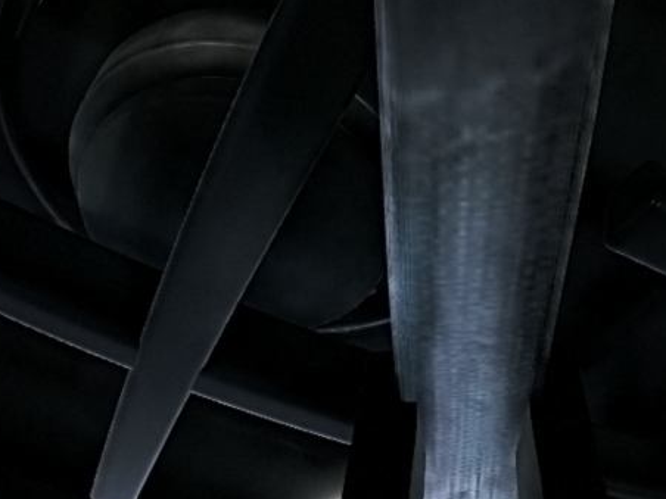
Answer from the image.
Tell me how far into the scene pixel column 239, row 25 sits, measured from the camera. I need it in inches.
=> 4.2 inches
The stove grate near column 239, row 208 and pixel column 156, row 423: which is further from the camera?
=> Pixel column 156, row 423
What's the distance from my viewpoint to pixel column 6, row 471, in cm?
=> 19.0 centimetres
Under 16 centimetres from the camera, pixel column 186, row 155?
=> Yes
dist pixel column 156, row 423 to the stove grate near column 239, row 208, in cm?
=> 5.8 centimetres
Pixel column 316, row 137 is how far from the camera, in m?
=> 0.070 metres
